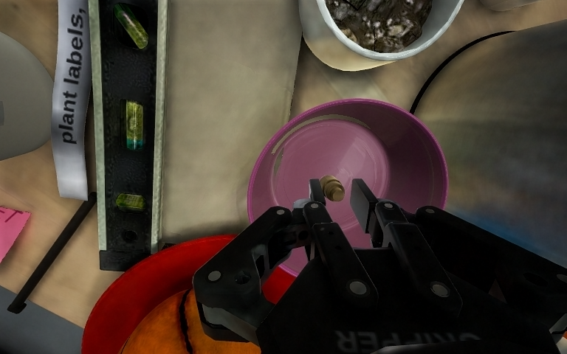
Is the white round container at <345, 51> farther from the camera than the white printed strip at <71, 127>? Write 1 for yes and 0 for no.
Answer:
0
Is the thin black rod at <26, 290> farther from the camera than point <494, 137>? Write 1 for yes and 0 for no.
Answer:
1
Is point <128, 43> farther from the camera than point <495, 127>? Write 1 for yes and 0 for no.
Answer:
1
Is point <332, 243> farther from the camera than point <248, 86>? Write 1 for yes and 0 for no.
Answer:
0
Is point <238, 309> farther from the camera than point <458, 209>? Write 1 for yes and 0 for no.
Answer:
0
Measure the straight-line distance from the white round container at <345, 51> to point <332, 243>. (in cm)
Answer:
9.8 centimeters
